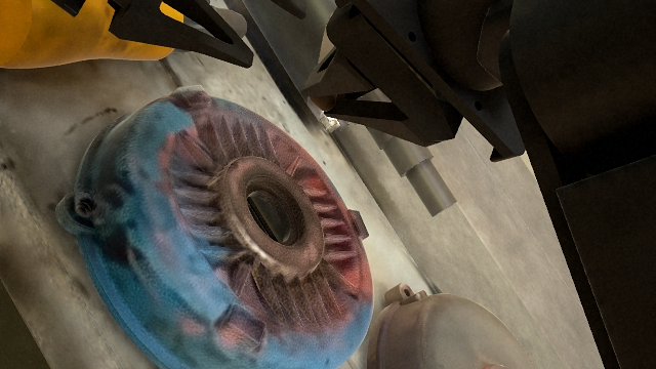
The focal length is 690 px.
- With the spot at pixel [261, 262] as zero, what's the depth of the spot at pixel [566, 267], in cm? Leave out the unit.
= 61.9
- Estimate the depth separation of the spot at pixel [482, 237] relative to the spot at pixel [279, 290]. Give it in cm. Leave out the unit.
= 43.0
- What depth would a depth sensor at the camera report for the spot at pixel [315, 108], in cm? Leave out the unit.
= 67.6
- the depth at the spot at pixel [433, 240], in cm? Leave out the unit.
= 76.4
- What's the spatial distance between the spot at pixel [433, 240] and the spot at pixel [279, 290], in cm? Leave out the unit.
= 35.4
